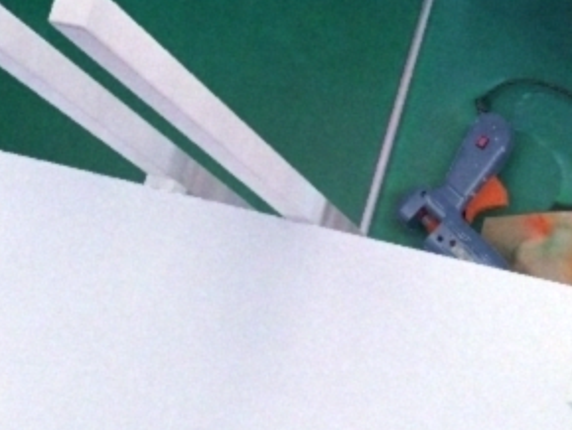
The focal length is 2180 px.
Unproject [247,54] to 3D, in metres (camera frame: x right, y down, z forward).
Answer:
(-0.044, -0.183, 2.482)

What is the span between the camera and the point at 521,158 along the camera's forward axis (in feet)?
7.787

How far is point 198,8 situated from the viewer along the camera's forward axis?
98.81 inches

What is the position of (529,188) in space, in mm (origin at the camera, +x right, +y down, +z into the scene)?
(265, -29, 2364)

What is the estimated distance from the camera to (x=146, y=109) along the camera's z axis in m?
2.499

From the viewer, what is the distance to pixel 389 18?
2.447 metres

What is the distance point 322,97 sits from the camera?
8.031 ft

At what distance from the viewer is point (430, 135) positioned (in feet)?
7.893

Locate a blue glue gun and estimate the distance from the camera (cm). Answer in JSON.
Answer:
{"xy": [480, 162], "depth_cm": 234.9}

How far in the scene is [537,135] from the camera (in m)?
2.375

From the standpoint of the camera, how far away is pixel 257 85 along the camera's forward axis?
2471 mm
